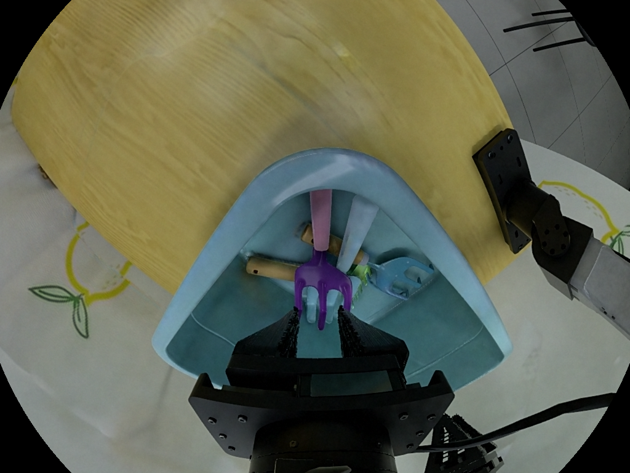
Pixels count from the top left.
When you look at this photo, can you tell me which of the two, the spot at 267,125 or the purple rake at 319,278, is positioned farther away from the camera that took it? The purple rake at 319,278
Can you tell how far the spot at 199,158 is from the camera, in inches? 9.5 in
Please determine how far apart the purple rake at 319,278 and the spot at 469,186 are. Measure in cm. 23.1 cm
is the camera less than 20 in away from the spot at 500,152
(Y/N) Y
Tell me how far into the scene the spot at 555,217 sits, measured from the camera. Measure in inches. 5.8 in
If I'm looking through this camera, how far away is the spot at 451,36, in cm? 16.1 cm
